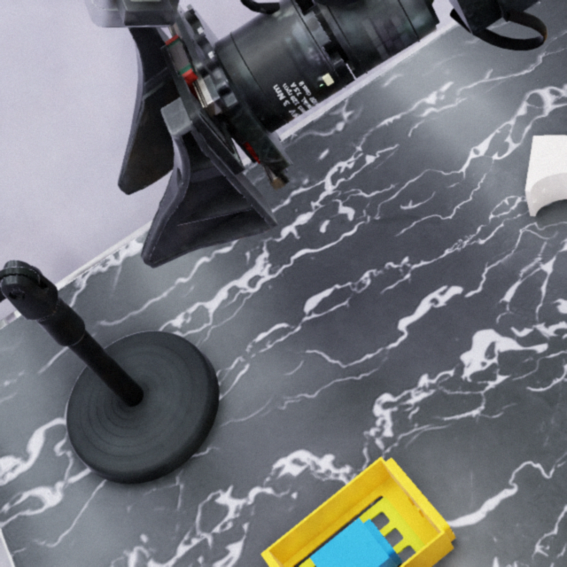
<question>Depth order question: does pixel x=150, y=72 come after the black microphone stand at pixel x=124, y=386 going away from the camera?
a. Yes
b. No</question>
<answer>b</answer>
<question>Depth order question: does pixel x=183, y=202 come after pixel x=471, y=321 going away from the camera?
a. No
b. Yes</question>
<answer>a</answer>
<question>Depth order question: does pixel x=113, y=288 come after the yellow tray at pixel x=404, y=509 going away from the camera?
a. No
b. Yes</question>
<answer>b</answer>
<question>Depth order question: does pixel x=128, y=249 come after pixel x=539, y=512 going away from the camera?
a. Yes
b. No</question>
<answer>a</answer>
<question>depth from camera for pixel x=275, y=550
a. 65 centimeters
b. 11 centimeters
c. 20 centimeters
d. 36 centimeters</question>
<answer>a</answer>
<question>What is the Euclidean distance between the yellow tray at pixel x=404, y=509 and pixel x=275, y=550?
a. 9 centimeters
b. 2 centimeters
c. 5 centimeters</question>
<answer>a</answer>
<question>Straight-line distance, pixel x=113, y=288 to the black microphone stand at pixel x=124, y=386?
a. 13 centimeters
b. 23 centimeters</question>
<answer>a</answer>
